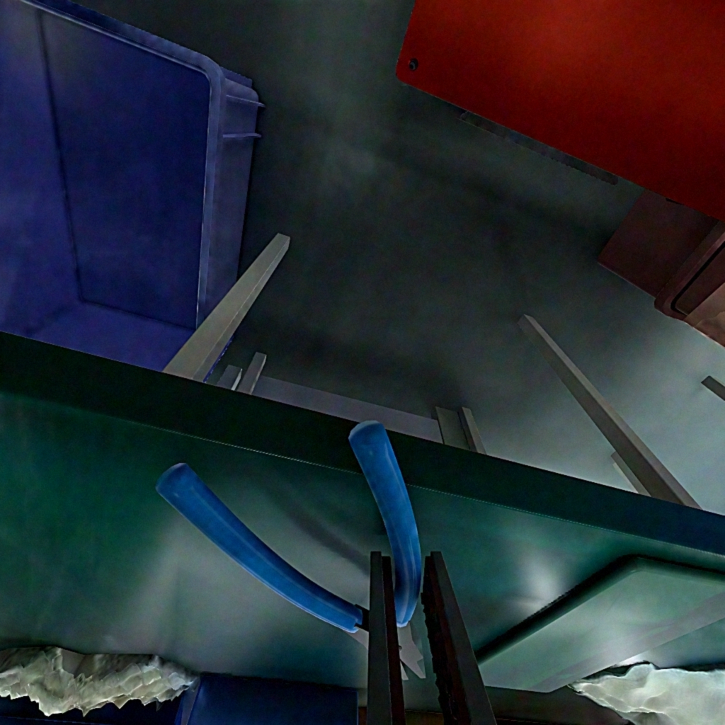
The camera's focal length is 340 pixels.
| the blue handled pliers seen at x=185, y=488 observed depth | 83 millimetres |
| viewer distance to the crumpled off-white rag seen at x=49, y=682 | 210 millimetres |
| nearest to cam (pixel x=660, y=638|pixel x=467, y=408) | pixel x=660, y=638 |
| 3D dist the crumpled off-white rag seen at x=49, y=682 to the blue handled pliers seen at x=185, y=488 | 258 millimetres |
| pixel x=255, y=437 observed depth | 114 millimetres |
